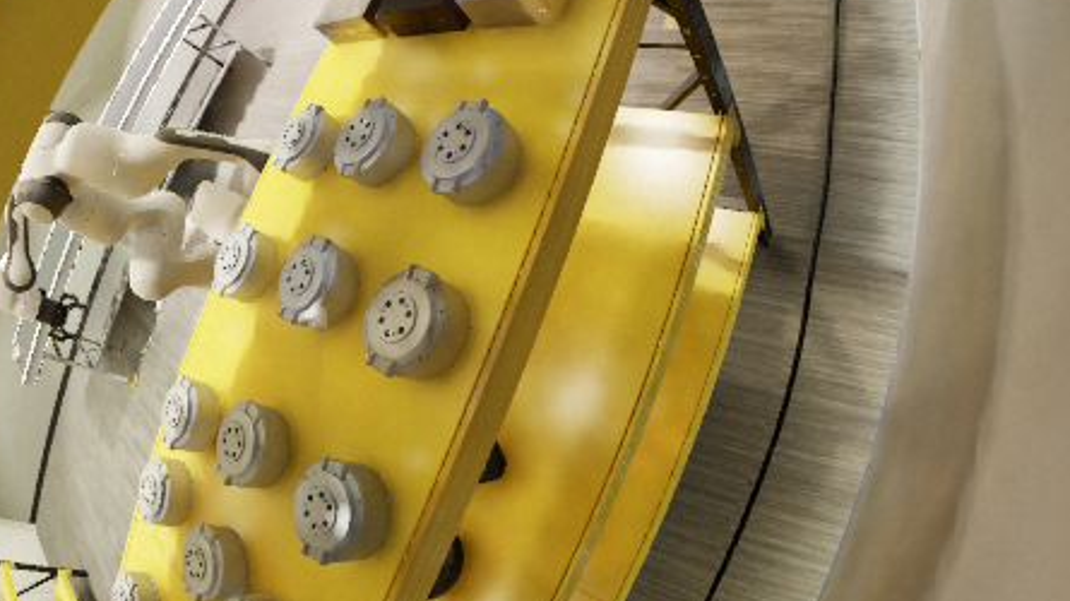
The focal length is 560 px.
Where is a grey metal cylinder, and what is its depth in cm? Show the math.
Position in the image: (467, 145)
Edges: (435, 193), (507, 121)
Size in the image = √((507 − 435)² + (193 − 121)²) = 102 px
Physical size ≈ 9.1 cm
Distance from the camera = focal length × physical size / size in the image = 560 × 9.1 / 102 = 50.0 cm
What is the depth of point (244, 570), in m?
0.50
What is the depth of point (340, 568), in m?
0.45
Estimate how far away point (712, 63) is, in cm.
75.3
